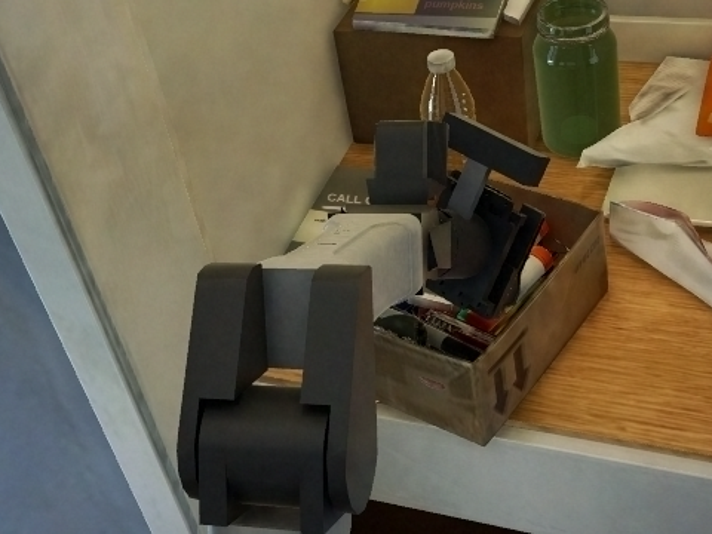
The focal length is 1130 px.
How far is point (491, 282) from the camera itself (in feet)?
3.061

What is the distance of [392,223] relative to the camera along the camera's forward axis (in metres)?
0.732

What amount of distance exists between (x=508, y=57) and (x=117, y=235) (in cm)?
53.1

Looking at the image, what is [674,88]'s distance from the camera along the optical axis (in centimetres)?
135.1

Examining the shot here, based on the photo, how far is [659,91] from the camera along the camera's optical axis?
135.2 cm

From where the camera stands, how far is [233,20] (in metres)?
1.093

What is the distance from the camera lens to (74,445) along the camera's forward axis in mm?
1123

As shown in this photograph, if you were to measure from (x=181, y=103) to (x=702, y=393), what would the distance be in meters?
0.538

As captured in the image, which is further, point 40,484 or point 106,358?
point 40,484

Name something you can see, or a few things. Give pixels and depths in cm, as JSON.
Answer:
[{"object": "white crumpled sheet", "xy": [632, 144], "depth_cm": 124.9}]

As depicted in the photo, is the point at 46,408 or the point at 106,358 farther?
the point at 46,408

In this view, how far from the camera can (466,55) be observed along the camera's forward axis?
1.262m

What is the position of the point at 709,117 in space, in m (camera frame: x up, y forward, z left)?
(0.166, 1.267, -0.395)

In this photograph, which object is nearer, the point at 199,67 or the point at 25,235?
the point at 25,235

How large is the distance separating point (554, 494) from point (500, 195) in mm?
307

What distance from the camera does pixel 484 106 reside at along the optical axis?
129.8 cm

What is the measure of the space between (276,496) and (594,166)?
822mm

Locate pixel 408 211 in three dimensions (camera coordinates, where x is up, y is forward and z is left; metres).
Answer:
(0.039, 0.795, -0.037)
